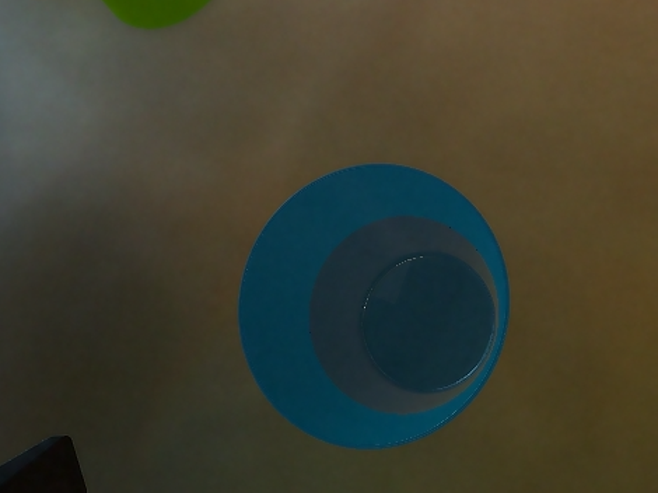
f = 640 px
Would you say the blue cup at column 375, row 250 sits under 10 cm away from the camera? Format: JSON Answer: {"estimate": false}
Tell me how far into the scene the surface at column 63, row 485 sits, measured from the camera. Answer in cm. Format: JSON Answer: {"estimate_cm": 11.0}
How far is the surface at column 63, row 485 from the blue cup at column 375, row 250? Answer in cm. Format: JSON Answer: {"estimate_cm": 13.1}
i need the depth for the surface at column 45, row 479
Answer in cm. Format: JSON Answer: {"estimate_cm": 10.4}
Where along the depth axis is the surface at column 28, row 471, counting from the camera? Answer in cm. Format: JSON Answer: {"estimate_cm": 10.0}
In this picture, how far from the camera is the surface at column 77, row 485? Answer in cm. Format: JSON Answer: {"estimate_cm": 11.4}
